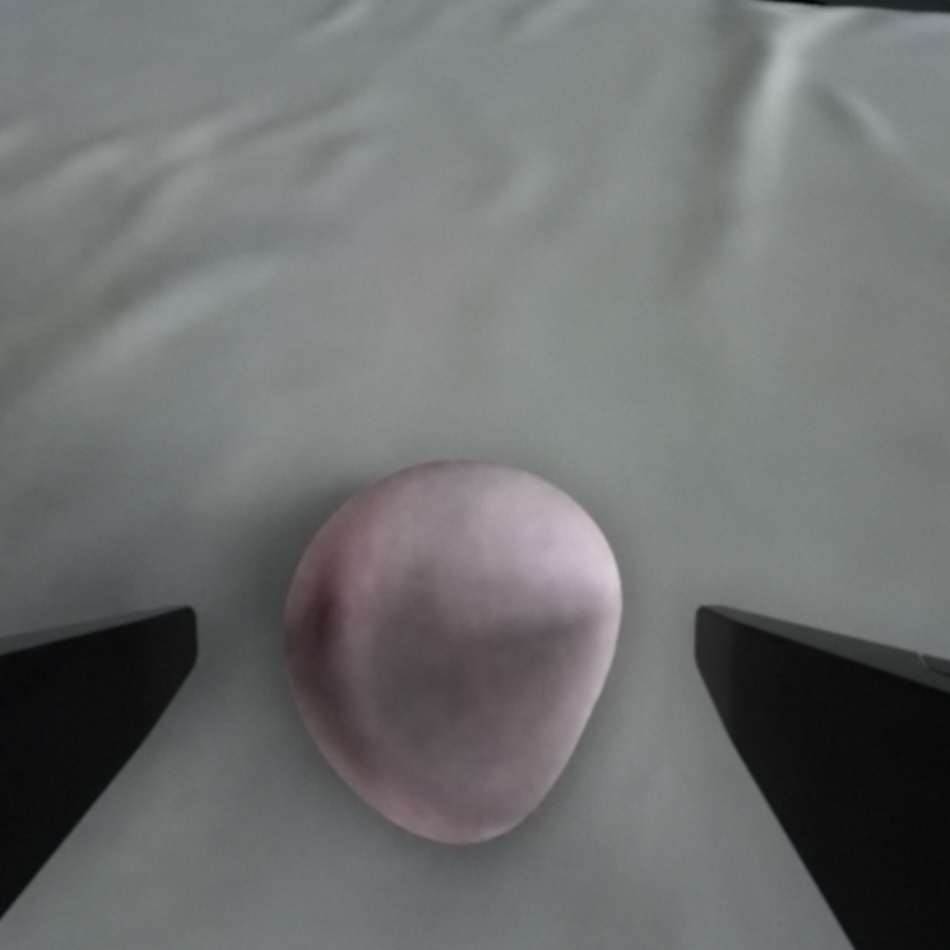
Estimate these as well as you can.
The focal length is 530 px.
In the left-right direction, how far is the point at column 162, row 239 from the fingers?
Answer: left 12.3 centimetres
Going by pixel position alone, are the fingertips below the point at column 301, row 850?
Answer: no
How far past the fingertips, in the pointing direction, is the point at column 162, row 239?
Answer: approximately 12.6 centimetres
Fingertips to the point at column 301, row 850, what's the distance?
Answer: approximately 6.0 centimetres
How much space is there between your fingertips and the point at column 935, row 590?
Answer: approximately 12.7 centimetres
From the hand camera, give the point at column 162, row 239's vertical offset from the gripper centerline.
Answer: up 10.8 centimetres
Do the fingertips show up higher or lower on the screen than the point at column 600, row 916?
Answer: higher
